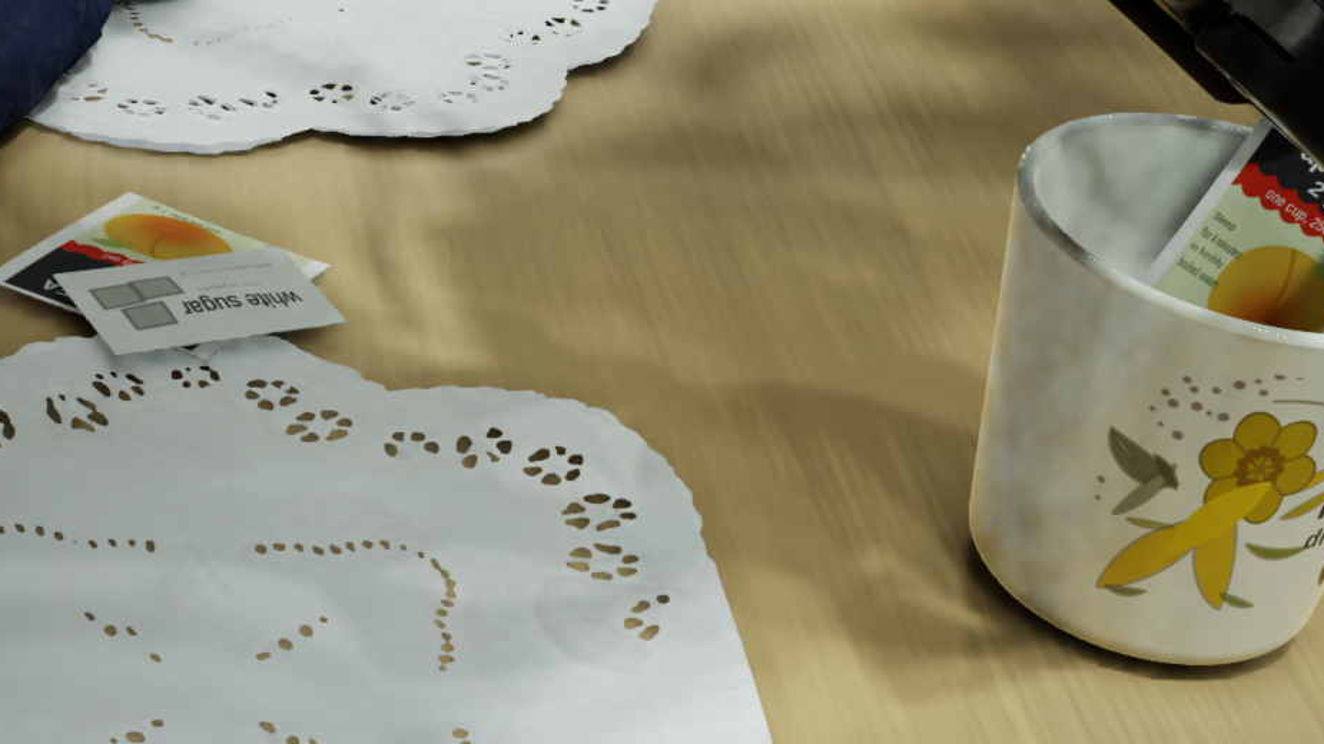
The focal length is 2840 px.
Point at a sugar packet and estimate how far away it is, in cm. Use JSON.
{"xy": [255, 288], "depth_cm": 65.0}
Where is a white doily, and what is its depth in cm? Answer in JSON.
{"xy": [538, 621], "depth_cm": 56.8}
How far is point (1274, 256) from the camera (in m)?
0.588
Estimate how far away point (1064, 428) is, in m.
0.569
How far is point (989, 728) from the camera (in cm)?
56.5
